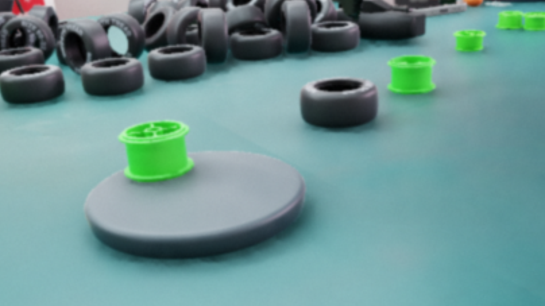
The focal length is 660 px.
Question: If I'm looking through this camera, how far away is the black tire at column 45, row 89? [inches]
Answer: 20.7

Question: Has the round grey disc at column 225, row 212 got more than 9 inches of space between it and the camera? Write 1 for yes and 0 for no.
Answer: 1

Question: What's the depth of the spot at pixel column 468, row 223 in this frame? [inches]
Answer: 11.3

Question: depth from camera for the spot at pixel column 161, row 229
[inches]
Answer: 10.6

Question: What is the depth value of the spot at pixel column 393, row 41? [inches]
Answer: 26.7

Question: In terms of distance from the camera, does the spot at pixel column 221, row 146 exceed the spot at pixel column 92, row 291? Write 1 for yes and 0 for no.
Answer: 1

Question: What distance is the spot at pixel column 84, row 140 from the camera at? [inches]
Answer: 16.9

